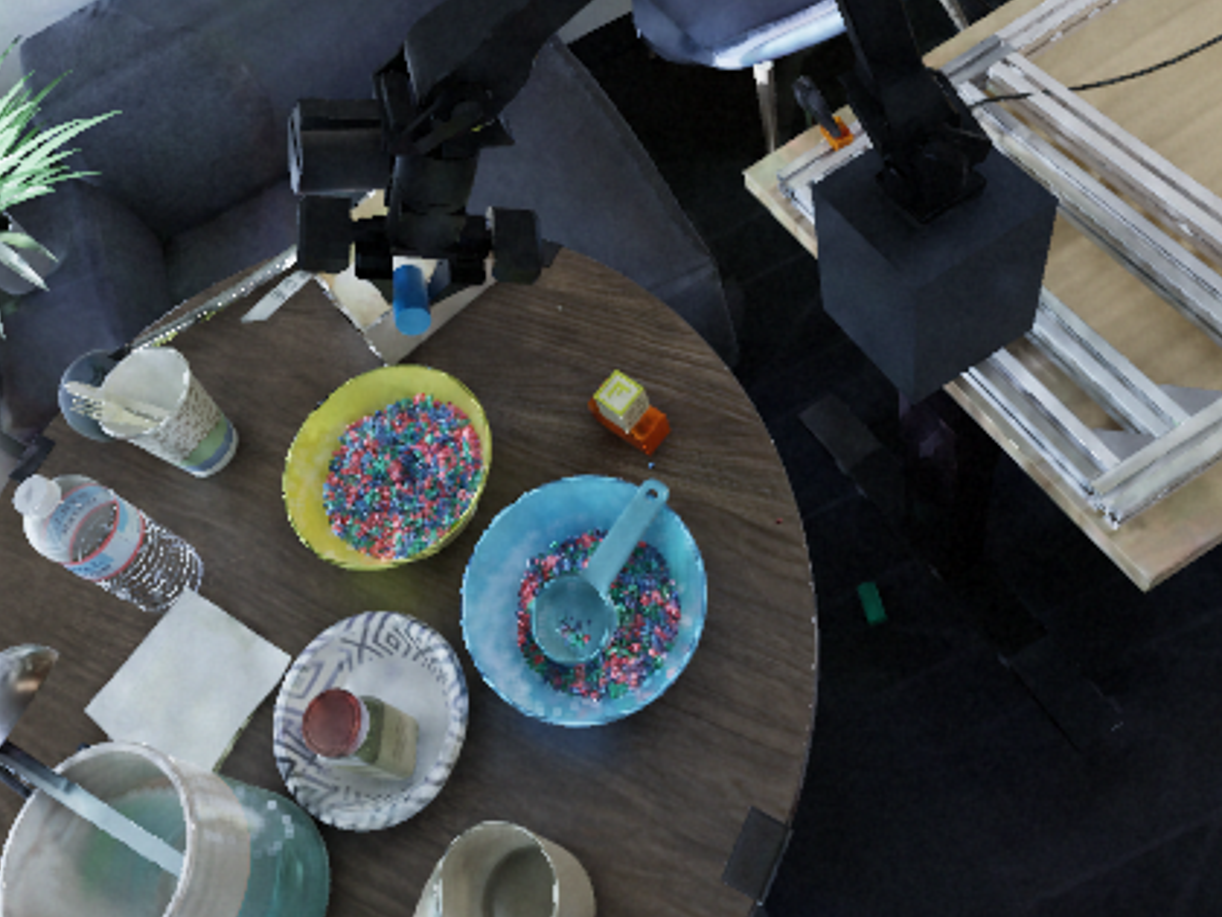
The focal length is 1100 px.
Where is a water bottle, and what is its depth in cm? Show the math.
Position in the image: (117, 531)
Opposite edges: (93, 581), (136, 509)
Size in pixels = √((136 - 93)² + (581 - 509)²) = 84 px
True size ≈ 6.2 cm
Depth = focal length · true size / size in pixels = 1100 · 6.2 / 84 = 81.2 cm
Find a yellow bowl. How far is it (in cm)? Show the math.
Position in the image: (306, 493)
Opposite edges: (386, 366), (386, 567)
Size in pixels = 567 - 366 = 201 px
True size ≈ 16.6 cm
Depth = focal length · true size / size in pixels = 1100 · 16.6 / 201 = 90.8 cm
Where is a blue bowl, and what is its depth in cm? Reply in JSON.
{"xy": [589, 507], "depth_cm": 82.8}
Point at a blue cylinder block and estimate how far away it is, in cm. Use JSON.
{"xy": [411, 292], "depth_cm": 88.5}
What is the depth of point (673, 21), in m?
2.106
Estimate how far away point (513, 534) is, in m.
0.826
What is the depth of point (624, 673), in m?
0.780
